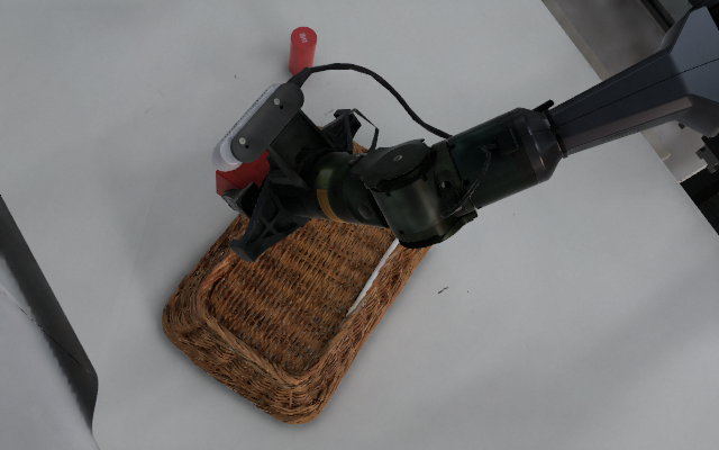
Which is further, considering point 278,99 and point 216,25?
point 216,25

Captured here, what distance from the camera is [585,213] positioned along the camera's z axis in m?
0.98

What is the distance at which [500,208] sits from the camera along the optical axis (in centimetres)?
97.0

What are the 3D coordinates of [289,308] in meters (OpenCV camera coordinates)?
(-0.069, 0.082, 0.847)

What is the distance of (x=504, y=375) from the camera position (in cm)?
90.7

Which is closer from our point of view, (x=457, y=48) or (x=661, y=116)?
(x=661, y=116)

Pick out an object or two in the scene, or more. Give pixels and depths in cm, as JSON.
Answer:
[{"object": "brown wicker basket", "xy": [216, 342], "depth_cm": 83.5}, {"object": "red cylinder", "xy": [302, 56], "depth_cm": 95.3}]

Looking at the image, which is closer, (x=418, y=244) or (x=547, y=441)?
(x=418, y=244)

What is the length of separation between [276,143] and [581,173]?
17.67 inches

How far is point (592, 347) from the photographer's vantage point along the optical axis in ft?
3.05

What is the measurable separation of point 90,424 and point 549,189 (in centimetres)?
56.0

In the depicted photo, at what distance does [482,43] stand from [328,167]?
431 mm

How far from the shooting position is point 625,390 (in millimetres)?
917

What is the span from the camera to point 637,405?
91.3 cm

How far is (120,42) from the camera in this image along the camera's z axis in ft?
3.22

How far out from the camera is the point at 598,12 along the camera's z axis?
1405mm

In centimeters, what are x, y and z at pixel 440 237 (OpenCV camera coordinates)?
(6.0, 0.9, 63.3)

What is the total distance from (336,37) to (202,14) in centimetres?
15.8
